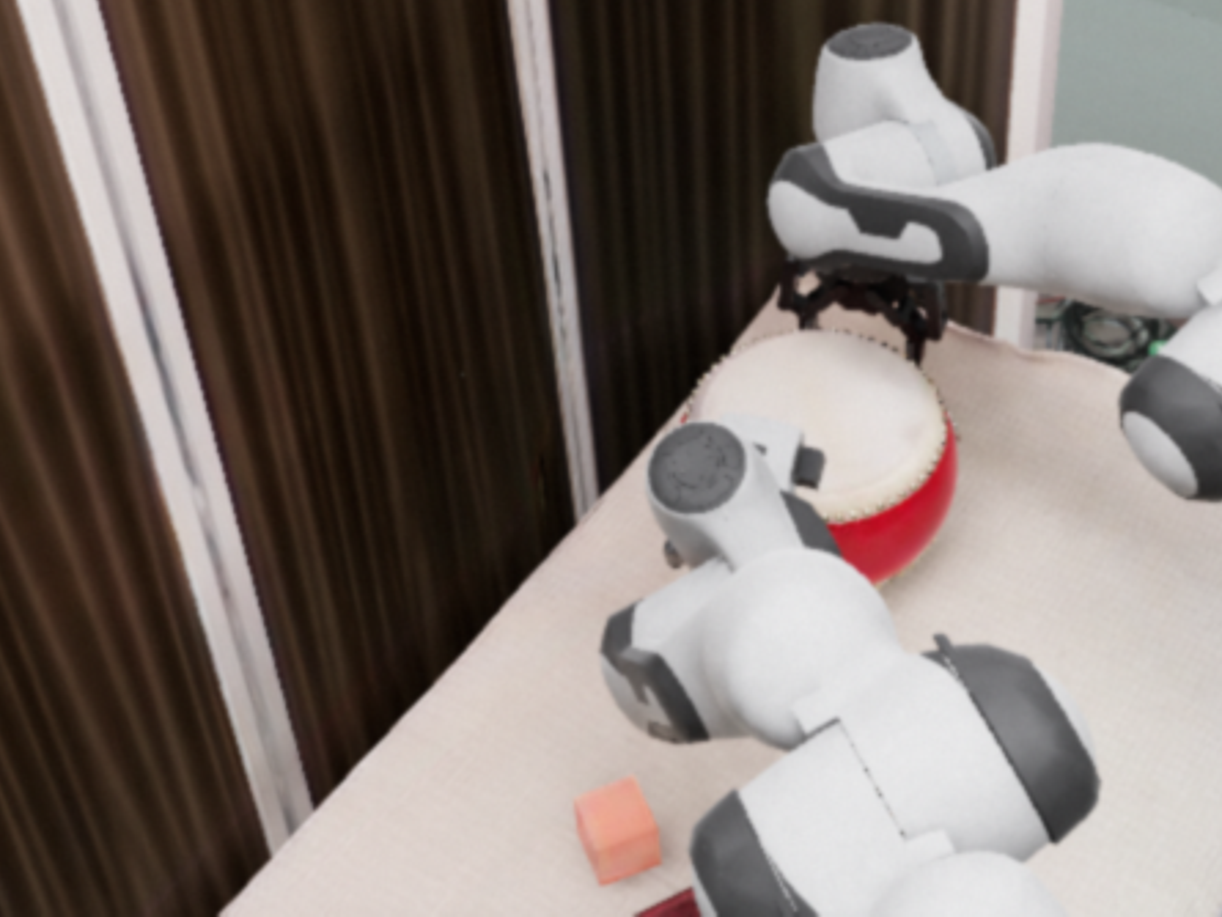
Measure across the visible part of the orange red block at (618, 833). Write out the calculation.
Physical size ≈ 6.8 cm
Edges: (600, 788), (634, 872)
Size in the image = √((634 − 600)² + (872 − 788)²) = 91 px
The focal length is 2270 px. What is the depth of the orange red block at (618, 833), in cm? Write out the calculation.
Distance = focal length × physical size / size in the image = 2270 × 6.8 / 91 = 169.6 cm
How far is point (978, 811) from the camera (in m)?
1.118
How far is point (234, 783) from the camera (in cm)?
213.4
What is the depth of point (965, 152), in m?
1.749
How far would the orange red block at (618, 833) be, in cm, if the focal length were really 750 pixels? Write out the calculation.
Distance = focal length × physical size / size in the image = 750 × 6.8 / 91 = 56.0 cm
